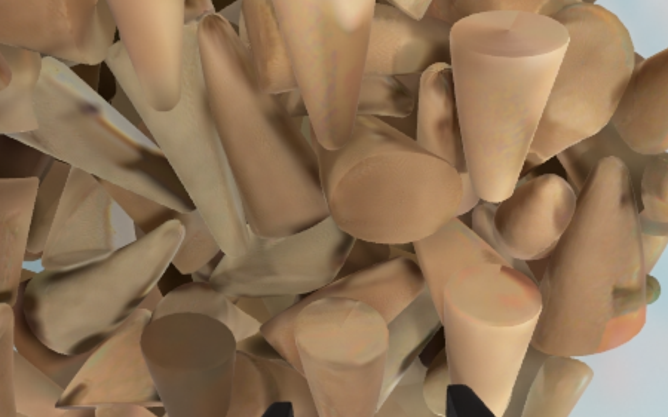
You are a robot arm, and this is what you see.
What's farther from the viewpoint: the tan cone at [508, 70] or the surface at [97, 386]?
The surface at [97, 386]
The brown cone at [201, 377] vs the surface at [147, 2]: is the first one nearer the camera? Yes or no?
No
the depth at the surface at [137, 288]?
145 mm
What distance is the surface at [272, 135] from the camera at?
128 mm
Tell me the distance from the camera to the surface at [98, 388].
149 mm
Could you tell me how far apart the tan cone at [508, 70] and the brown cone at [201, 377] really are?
74 mm
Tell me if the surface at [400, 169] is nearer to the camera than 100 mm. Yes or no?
No
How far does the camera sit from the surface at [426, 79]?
119 mm
